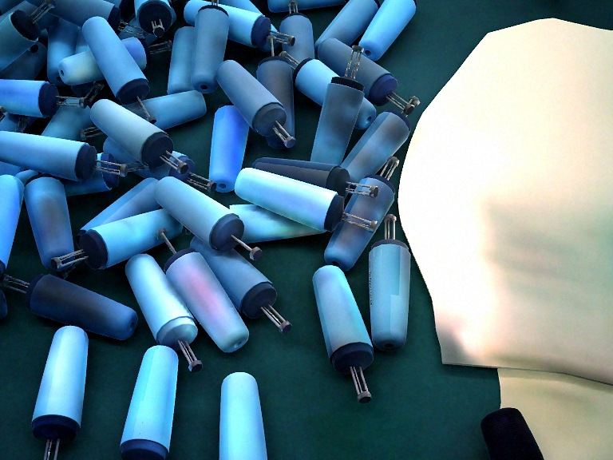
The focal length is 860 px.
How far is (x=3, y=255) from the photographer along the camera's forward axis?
2.353 feet

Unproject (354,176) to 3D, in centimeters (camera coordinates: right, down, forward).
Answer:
(4.4, -4.9, 78.2)

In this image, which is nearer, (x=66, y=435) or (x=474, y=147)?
(x=66, y=435)

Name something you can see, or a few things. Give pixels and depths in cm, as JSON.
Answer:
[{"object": "light blue cylinder", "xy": [57, 408], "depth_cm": 64.1}]

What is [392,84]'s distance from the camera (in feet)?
2.74

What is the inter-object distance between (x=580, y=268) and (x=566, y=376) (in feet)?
0.34

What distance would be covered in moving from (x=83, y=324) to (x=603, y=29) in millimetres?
622

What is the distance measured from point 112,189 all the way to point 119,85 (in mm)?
102

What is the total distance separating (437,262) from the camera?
742 mm

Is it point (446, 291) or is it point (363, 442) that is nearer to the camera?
point (363, 442)

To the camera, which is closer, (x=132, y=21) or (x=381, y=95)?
(x=381, y=95)

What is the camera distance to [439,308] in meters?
0.71

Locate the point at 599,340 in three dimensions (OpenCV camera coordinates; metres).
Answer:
(0.234, 0.088, 0.684)

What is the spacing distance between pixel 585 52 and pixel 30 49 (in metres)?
0.59

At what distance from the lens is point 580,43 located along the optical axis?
90.9cm

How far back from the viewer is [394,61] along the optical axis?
91.6cm

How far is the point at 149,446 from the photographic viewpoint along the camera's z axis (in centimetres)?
62.0

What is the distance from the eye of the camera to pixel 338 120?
0.79m
